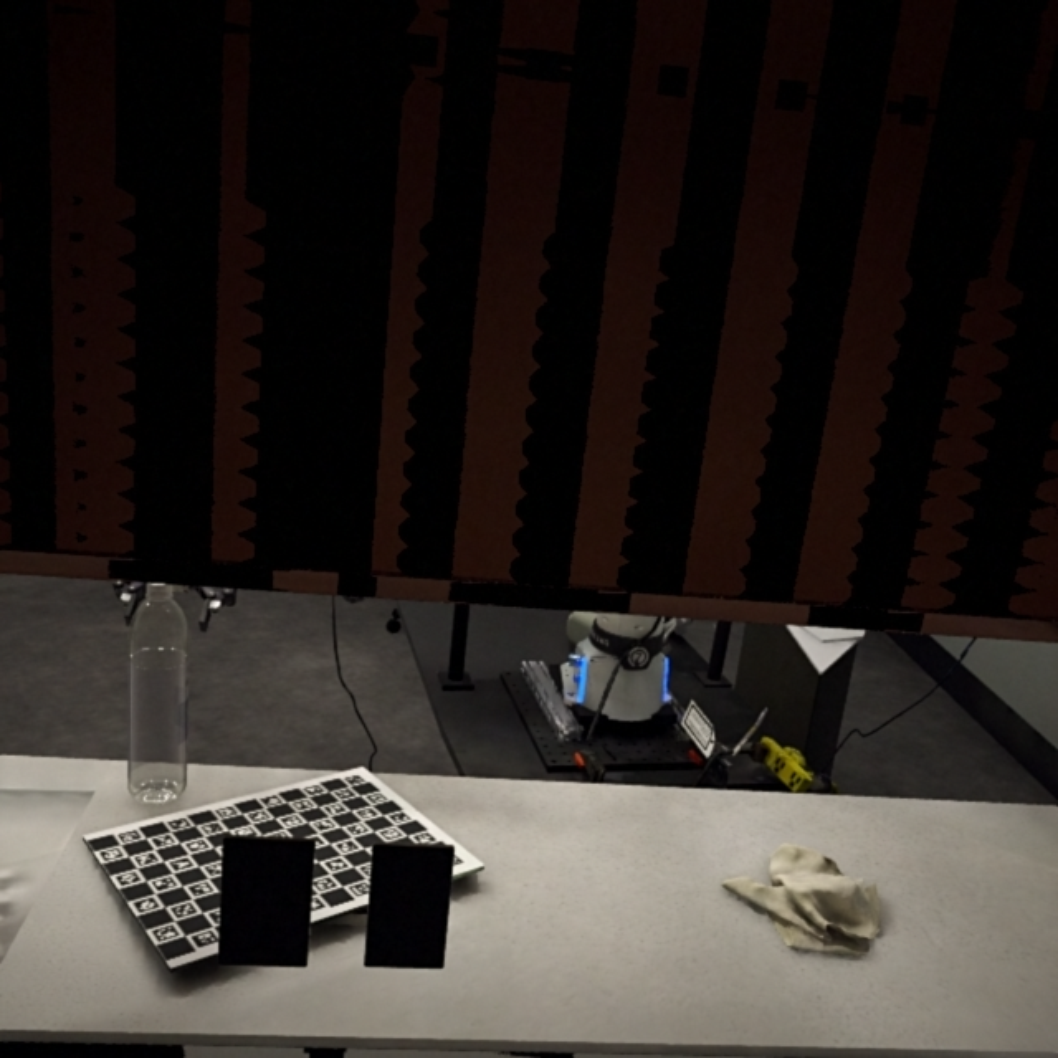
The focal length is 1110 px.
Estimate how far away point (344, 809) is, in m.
1.426
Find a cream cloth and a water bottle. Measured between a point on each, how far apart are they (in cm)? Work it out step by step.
Cream cloth: pixel (840, 916), depth ~ 131.6 cm
Water bottle: pixel (162, 685), depth ~ 136.1 cm
Difference across the image ~ 85.8 cm
Depth difference = 136.1 - 131.6 = 4.5 cm
Distance = sqrt(difference across the image**2 + depth difference**2) = sqrt(85.8**2 + 4.5**2) = 85.9 cm
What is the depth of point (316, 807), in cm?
142.5
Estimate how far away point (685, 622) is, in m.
2.225
